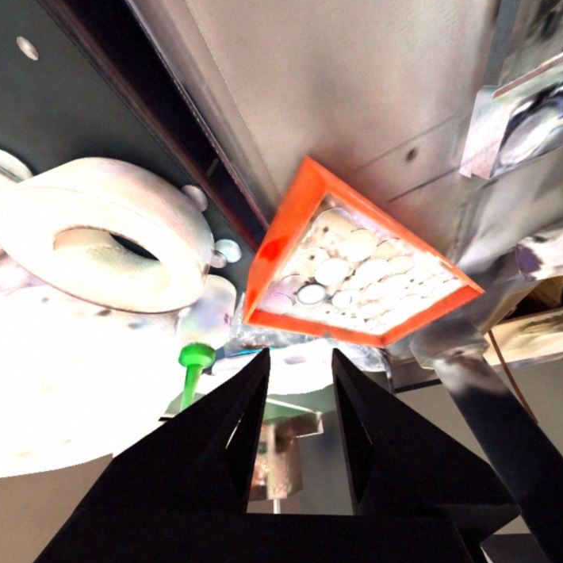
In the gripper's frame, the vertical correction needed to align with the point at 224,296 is 1.6 centimetres down.
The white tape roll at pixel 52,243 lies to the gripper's left.
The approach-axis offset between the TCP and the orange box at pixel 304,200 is 2.7 centimetres.
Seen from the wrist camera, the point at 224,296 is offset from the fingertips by 9.8 centimetres to the left.
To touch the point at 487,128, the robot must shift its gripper 12.0 centimetres to the right, 13.0 centimetres up and 7.1 centimetres forward.
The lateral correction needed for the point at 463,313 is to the right.
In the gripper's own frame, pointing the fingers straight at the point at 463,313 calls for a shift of 30.4 centimetres to the right and 9.3 centimetres down.
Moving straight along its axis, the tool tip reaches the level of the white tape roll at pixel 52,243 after 4.4 centimetres.
